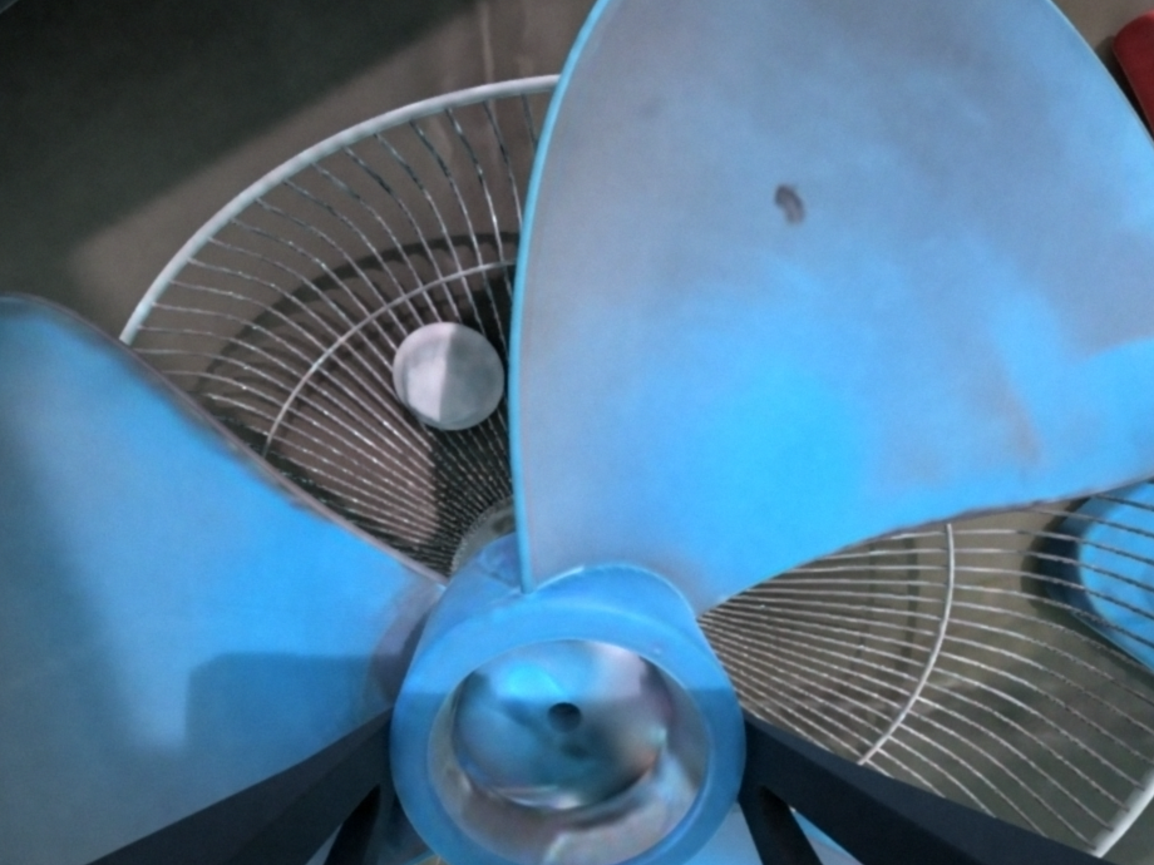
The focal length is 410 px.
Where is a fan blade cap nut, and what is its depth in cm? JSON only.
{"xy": [460, 367], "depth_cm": 16.1}
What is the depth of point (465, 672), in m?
0.08
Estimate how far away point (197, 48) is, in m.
0.17
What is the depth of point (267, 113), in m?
0.17
